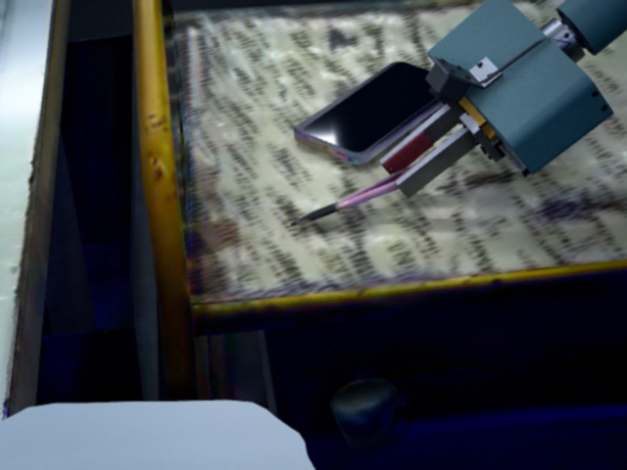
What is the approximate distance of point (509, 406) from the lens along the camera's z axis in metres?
1.213

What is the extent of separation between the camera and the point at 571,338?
1287 millimetres

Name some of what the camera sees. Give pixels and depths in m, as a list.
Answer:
- black smartphone [359, 129]: 1.187 m
- dark tapered cylinder [354, 415]: 1.156 m

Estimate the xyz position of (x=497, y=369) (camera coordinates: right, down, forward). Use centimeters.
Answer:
(15.7, 11.5, 125.1)

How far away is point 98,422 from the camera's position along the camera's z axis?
24.66 inches

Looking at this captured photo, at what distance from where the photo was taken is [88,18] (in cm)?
250.1

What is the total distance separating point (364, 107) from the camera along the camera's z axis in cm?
121.4

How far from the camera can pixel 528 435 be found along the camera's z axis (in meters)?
1.186

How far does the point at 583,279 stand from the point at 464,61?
192 millimetres

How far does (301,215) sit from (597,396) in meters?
0.306

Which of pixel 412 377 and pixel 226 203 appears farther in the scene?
pixel 412 377

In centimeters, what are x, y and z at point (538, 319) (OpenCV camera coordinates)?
(20.1, 7.6, 130.9)

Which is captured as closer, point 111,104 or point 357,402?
point 357,402

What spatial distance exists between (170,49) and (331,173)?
0.263 m

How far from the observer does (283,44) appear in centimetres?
132.4

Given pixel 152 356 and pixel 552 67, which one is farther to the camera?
pixel 152 356

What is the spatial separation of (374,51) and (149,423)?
737 mm

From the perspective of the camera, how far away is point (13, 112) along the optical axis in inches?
32.83
